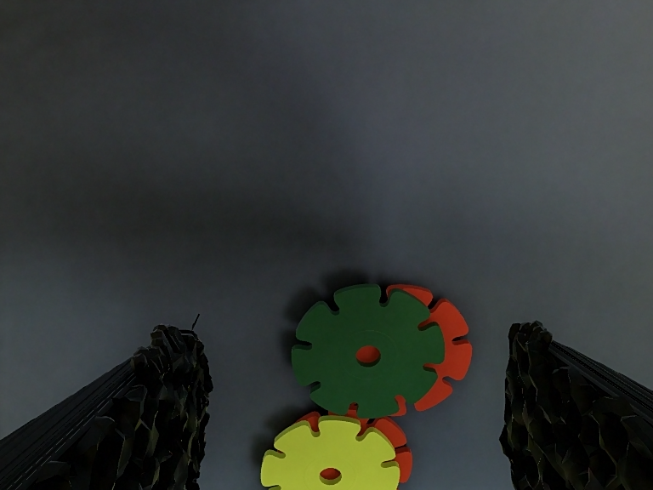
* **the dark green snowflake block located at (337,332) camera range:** 11.0cm
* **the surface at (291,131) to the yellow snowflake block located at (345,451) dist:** 7.5cm
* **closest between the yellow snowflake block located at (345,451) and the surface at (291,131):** the surface at (291,131)
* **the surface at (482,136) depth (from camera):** 10.1cm
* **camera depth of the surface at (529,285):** 11.3cm
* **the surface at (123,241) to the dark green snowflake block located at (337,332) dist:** 4.8cm
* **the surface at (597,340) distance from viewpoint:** 11.9cm
